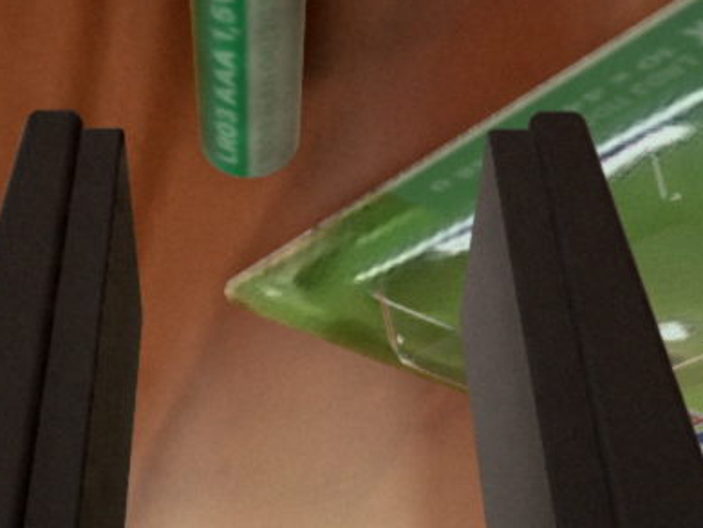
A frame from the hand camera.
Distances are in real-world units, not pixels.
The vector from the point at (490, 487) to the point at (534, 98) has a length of 2 in.
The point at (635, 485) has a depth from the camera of 3 in.
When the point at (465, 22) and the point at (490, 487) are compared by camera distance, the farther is the point at (465, 22).
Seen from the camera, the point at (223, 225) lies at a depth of 6 in.
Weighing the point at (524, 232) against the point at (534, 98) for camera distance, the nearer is the point at (524, 232).
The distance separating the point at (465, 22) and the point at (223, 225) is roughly 2 in.
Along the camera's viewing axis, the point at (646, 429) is 3 in out.
